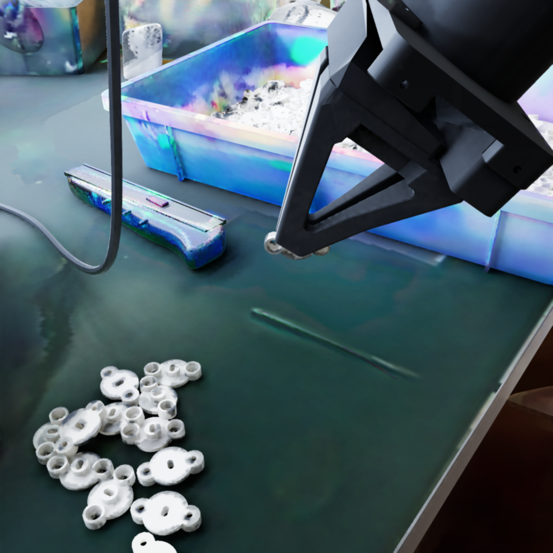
Question: Along the viewing direction, how far away is the blue utility knife at 152,221 (cm)?
Answer: 39.8

Question: whats closer to the camera the point at 359,303 or the white disc at 173,374
Answer: white disc at 173,374

Question: What distance is the dark grey cable at 115,163 from the camera at (cm)?
Answer: 23.6

Question: Depth to the point at 239,365, please. Use cm.
Answer: 31.5

